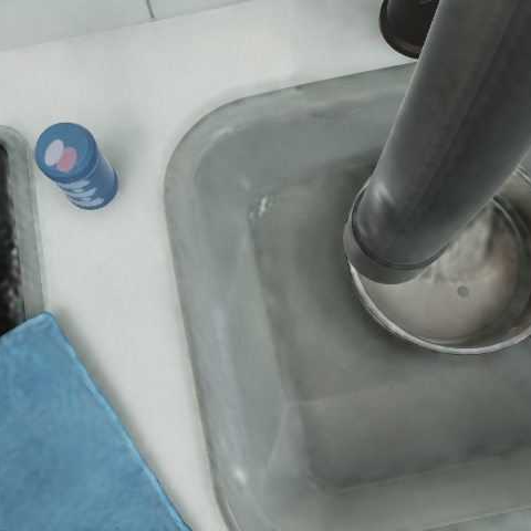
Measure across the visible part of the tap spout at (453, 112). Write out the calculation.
True span: about 2.0 cm
Edge pixels: (408, 85), (524, 157)
Apparent span = sqrt((524 - 408)^2 + (157 - 85)^2) = 137 px
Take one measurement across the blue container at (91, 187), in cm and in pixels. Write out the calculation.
True span: about 2.1 cm
Edge pixels: (57, 185), (98, 146)
Apparent span = sqrt((98 - 57)^2 + (185 - 146)^2) = 57 px
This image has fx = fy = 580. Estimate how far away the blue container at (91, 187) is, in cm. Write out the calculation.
Distance from the camera = focal length * true span / apparent span = 580 * 2.1 / 57 = 21.4 cm
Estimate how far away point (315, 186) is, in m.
0.296
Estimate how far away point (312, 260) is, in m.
0.287
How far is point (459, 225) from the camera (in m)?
0.104
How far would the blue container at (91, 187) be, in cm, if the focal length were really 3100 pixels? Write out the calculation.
Distance from the camera = focal length * true span / apparent span = 3100 * 2.1 / 57 = 114.2 cm
